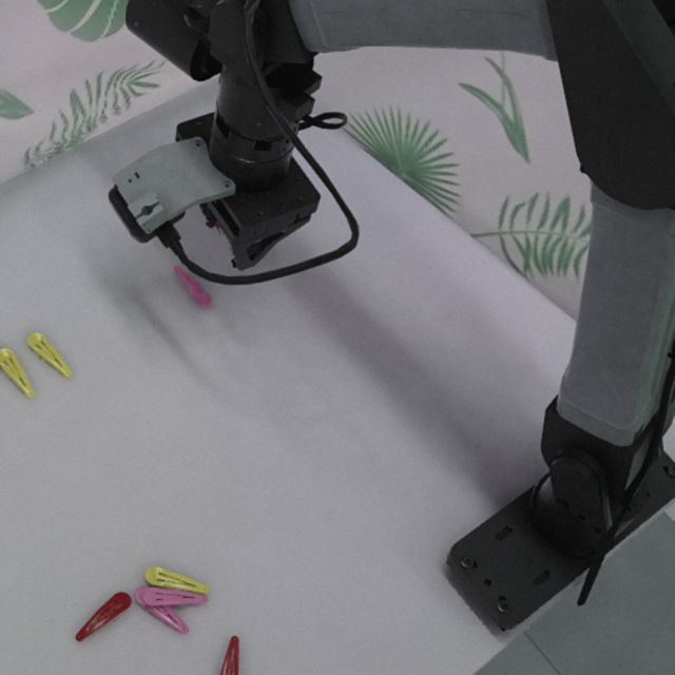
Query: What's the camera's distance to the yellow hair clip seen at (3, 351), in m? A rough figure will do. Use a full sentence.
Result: From the viewpoint of this photo, the yellow hair clip seen at (3, 351) is 0.85 meters away.
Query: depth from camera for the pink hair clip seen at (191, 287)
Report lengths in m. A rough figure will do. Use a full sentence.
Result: The distance between the lens and the pink hair clip seen at (191, 287) is 0.91 meters.
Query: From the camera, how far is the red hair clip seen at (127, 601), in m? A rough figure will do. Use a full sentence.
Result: The range from the camera to the red hair clip seen at (127, 601) is 0.77 meters.
